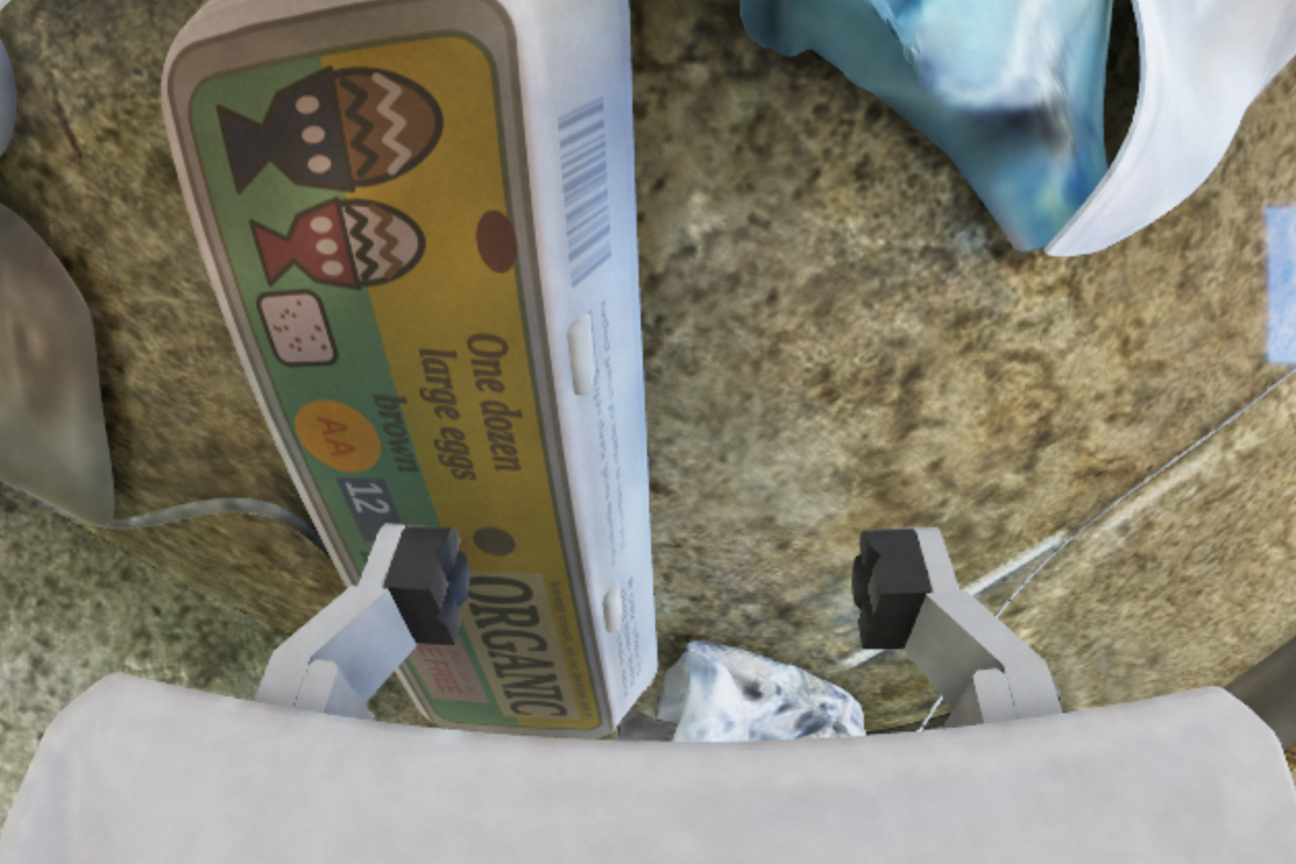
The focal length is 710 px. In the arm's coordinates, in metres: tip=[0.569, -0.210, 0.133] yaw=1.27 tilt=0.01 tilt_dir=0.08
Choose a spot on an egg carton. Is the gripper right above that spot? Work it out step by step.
Egg carton: at (428, 311)
Going straight down, the gripper lands at: (669, 289)
Gap right in the image ~ -0.048 m
Gap up in the image ~ 0.033 m, after correcting for the viewing angle (in raw pixels, the point is below the landing spot)
Image right, in the arm's axes = (cos(yaw), sin(yaw)) = (cos(1.27), sin(1.27)) = (0.296, 0.955)
Image up, in the arm's axes = (-sin(yaw), cos(yaw)) = (-0.955, 0.296)
Move = gap right * image right + gap up * image up = -0.048 * (0.296, 0.955) + 0.033 * (-0.955, 0.296) = (-0.046, -0.036) m
Target = tip + move = (0.569, -0.210) + (-0.046, -0.036) = (0.523, -0.246) m
Distance to move = sqrt((-0.046)**2 + (-0.036)**2) = 0.058 m
Lined up (within 0.02 m)? 0.058 >= 0.02, so no
